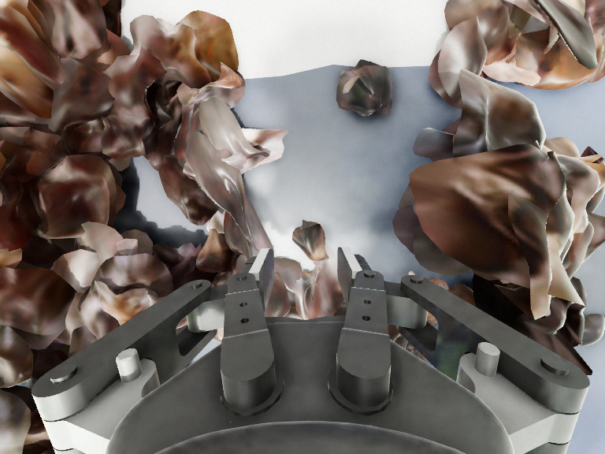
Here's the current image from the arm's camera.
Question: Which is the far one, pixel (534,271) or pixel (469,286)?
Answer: Pixel (469,286).

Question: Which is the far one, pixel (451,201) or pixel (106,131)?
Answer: Pixel (106,131).

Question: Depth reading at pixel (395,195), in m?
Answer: 0.206 m.

